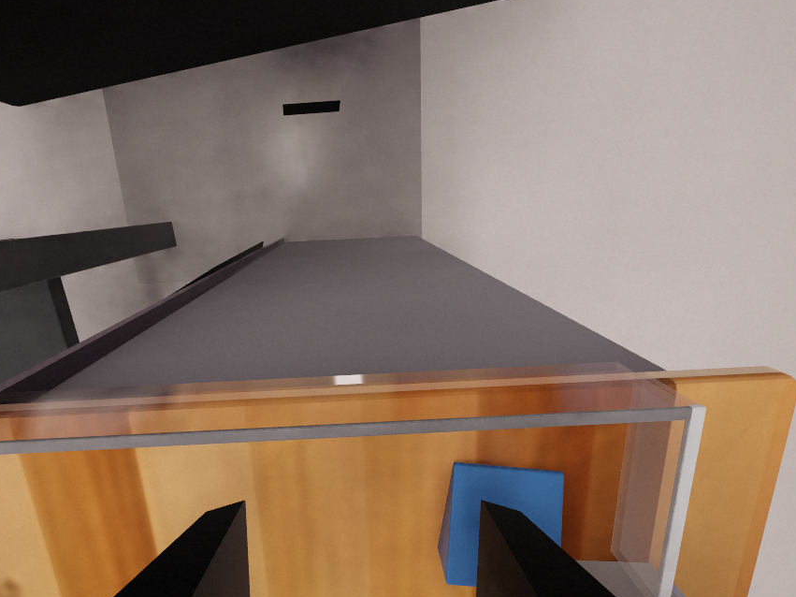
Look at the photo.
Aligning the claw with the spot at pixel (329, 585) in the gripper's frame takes 0.01 m to the left and 0.03 m down.
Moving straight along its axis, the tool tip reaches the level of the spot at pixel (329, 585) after 0.03 m.
